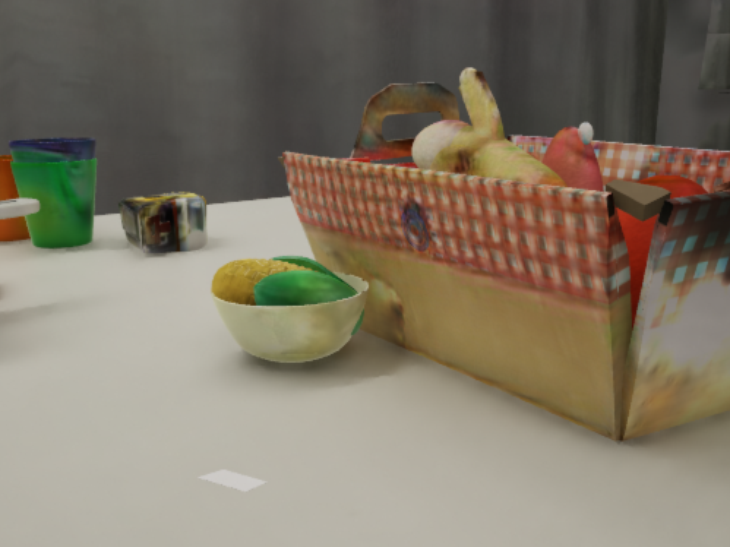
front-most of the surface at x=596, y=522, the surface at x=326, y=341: the surface at x=596, y=522
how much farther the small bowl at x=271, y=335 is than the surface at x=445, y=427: 2.4 inches
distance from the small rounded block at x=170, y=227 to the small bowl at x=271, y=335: 14.0 inches
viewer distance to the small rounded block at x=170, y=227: 28.5 inches
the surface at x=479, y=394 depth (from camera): 14.9 inches
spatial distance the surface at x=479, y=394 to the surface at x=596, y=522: 4.7 inches
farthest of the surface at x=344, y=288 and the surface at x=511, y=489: the surface at x=344, y=288
